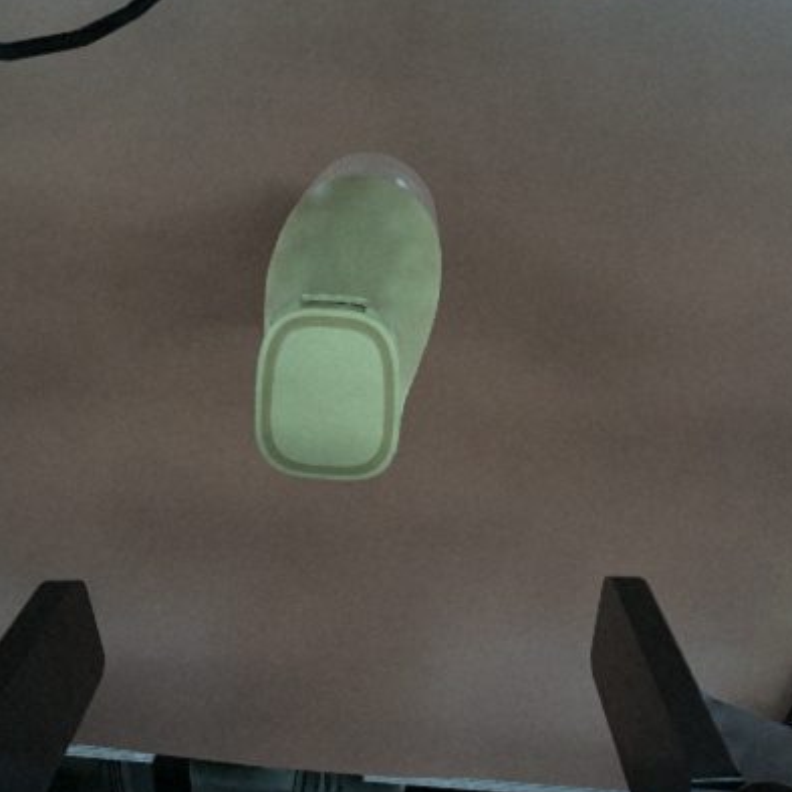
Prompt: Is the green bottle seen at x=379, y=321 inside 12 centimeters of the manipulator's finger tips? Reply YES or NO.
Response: YES

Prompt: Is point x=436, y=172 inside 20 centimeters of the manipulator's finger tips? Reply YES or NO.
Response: NO

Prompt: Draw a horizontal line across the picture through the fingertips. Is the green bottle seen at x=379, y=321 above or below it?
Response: above

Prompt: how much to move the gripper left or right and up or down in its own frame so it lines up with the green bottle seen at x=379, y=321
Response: right 0.4 centimeters, up 2.6 centimeters

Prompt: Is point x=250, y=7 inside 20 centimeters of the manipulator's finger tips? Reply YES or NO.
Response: NO

